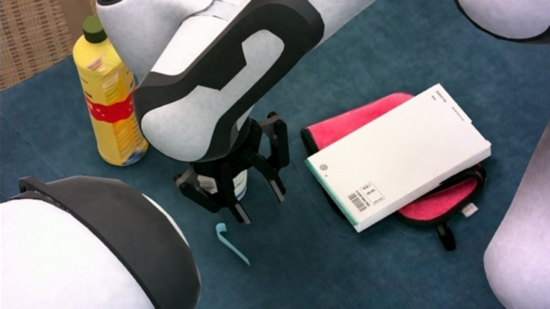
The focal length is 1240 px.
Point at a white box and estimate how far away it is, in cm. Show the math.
Location: (432, 117)
Opposite edges: (330, 196), (467, 116)
Apparent size = sqrt((467 - 330)^2 + (196 - 116)^2) = 159 px
Actual size ≈ 19.8 cm
Depth = focal length * actual size / apparent size = 1240 * 19.8 / 159 = 154.4 cm
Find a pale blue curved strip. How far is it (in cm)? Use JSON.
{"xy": [223, 226], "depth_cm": 147.4}
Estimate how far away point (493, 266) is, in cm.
102.9
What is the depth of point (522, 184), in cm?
103.2
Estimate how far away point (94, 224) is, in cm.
63.4
